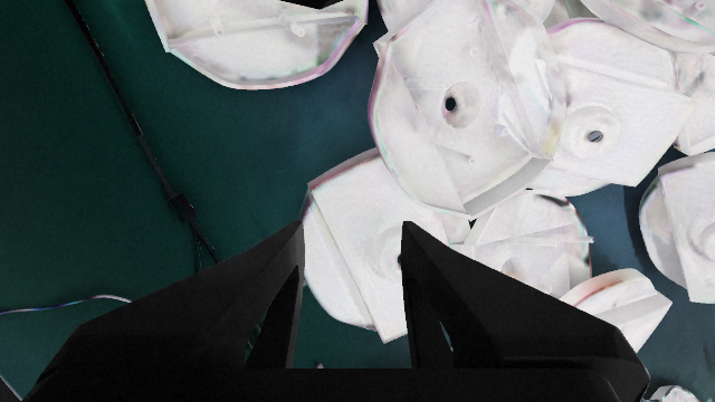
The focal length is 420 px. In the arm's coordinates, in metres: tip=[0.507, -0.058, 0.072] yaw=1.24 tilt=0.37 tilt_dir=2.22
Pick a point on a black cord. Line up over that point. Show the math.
Black cord: pixel (175, 203)
Where the gripper would land: (317, 185)
Offset right in the picture ≈ -0.078 m
Offset up in the picture ≈ -0.014 m
Picture right, in the arm's axes = (cos(yaw), sin(yaw)) = (cos(1.24), sin(1.24)) = (0.325, 0.946)
Picture up, in the arm's axes = (-sin(yaw), cos(yaw)) = (-0.946, 0.325)
Move = offset right * picture right + offset up * picture up = -0.078 * (0.325, 0.946) + (-0.014) * (-0.946, 0.325) = (-0.012, -0.078) m
Goal = tip + move = (0.507, -0.058) + (-0.012, -0.078) = (0.495, -0.136) m
Distance to move = sqrt((-0.012)^2 + (-0.078)^2) = 0.079 m
Lined up before the move (within 0.02 m)? 0.079 >= 0.02, so no
